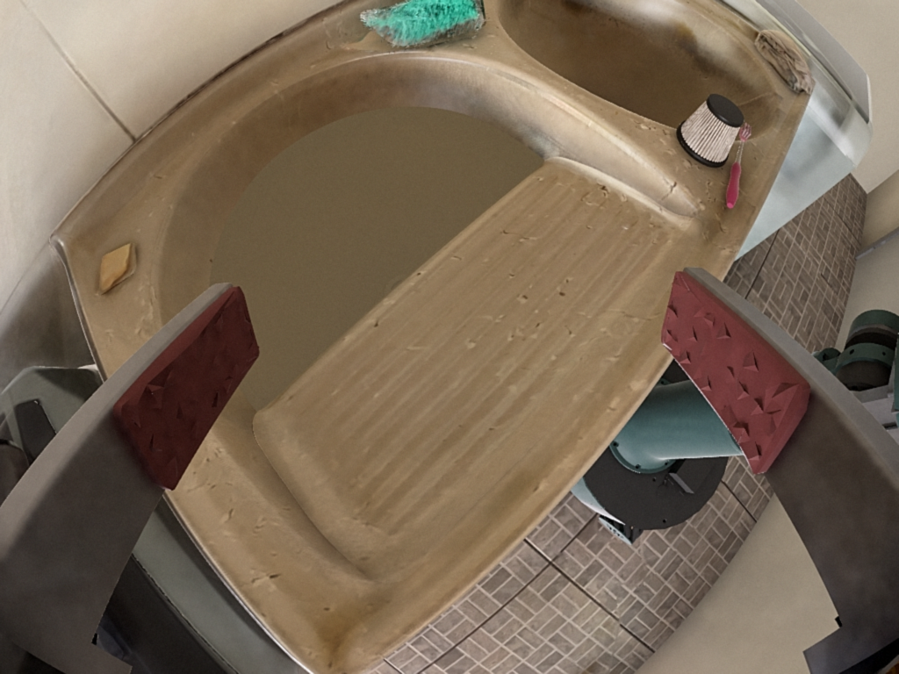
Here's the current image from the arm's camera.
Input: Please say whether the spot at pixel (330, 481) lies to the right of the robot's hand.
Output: nope
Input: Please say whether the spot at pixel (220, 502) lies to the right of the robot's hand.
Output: nope
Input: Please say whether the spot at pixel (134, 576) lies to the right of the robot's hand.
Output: nope
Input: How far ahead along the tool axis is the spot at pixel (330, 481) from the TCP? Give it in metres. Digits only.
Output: 0.136
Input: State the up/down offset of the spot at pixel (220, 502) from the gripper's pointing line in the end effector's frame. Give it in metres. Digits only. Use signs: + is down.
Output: 0.208
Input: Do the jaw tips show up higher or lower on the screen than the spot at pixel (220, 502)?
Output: higher
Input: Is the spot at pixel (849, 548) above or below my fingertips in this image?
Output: below
